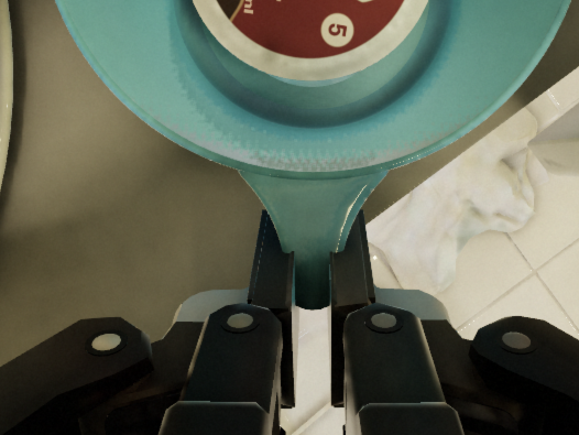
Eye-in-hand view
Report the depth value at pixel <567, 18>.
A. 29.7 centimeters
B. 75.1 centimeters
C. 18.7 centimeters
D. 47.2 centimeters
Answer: C
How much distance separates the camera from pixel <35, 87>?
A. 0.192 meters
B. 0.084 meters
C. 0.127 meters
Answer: A
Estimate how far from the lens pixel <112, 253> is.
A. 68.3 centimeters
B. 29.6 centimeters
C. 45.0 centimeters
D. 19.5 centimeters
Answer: D
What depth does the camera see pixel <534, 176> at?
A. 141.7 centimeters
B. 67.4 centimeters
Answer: B
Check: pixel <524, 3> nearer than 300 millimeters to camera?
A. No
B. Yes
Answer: B
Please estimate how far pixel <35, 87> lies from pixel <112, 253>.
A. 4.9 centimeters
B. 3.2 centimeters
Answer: A
